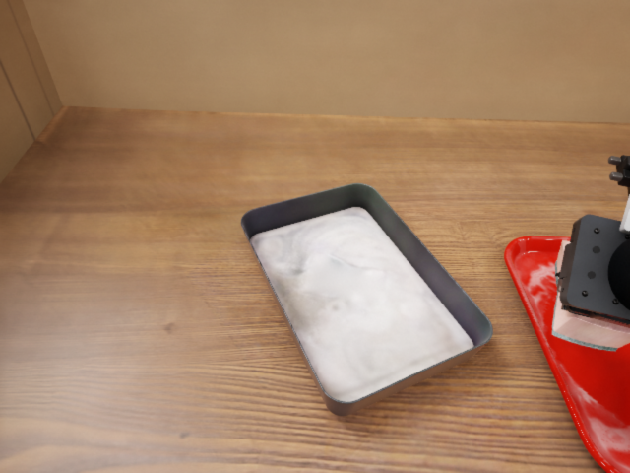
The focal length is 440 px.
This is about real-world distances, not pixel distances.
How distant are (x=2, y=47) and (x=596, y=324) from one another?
795 mm

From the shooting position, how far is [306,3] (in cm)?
67.8

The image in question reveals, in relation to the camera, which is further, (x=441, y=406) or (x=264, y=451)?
(x=441, y=406)

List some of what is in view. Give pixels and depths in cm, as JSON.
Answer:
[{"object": "rectangular pan", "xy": [405, 331], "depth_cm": 46.8}]

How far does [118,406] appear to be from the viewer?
405 mm

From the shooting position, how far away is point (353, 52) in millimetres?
732

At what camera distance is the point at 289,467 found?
374 millimetres

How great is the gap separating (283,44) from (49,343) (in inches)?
21.52

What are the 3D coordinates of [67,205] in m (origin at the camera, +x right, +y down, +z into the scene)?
(-0.337, -0.042, 0.600)

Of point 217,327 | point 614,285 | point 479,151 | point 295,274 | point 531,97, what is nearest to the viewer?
point 614,285

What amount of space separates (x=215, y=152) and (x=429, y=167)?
13.54 inches

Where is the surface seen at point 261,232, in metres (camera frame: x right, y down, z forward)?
(-0.069, -0.006, 0.563)

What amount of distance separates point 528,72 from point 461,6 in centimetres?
17.7

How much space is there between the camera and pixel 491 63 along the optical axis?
0.75 meters

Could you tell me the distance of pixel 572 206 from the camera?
646 millimetres

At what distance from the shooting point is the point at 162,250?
547 millimetres

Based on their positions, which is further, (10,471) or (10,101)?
(10,101)

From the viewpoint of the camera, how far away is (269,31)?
27.73 inches
